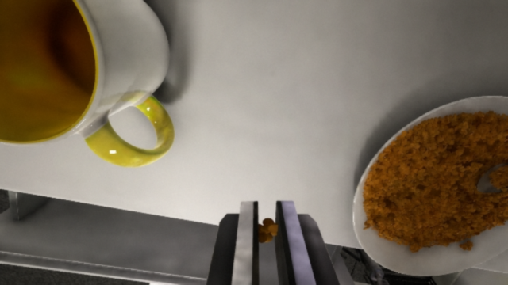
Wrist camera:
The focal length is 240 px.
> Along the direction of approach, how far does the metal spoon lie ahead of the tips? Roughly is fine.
Roughly 11cm
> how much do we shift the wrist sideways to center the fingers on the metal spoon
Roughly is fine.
Right 21cm
